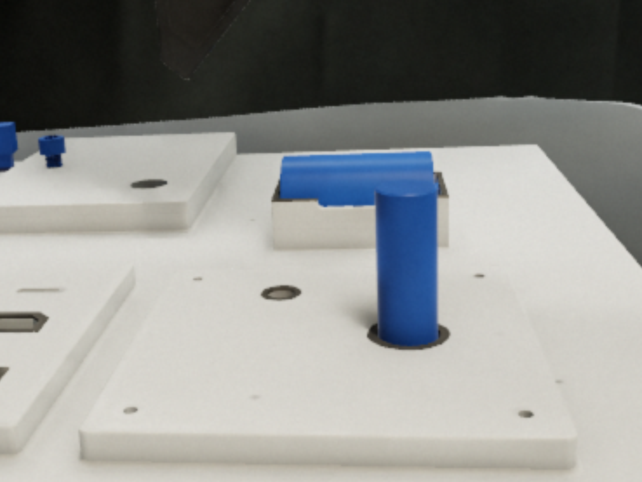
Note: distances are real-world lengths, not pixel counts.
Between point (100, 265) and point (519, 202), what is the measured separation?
18.8cm

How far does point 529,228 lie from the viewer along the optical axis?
372 mm

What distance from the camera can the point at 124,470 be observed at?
20.7 centimetres

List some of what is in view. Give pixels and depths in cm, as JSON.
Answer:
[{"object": "blue peg", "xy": [404, 260], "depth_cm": 24.0}]

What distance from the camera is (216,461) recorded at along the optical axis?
20.7cm

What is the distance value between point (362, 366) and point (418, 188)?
0.047 meters

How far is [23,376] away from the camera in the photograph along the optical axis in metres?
0.234

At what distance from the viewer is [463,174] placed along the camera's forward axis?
0.460 metres

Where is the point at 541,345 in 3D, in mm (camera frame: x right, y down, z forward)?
(61, 29, 267)

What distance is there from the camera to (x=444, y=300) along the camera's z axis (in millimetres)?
278

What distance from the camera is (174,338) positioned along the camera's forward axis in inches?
10.06

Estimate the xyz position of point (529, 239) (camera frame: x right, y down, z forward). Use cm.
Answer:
(7.8, -0.1, 35.9)

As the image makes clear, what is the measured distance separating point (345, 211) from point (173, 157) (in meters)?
0.146

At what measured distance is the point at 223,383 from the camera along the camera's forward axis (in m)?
0.228

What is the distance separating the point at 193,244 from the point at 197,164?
3.45 inches
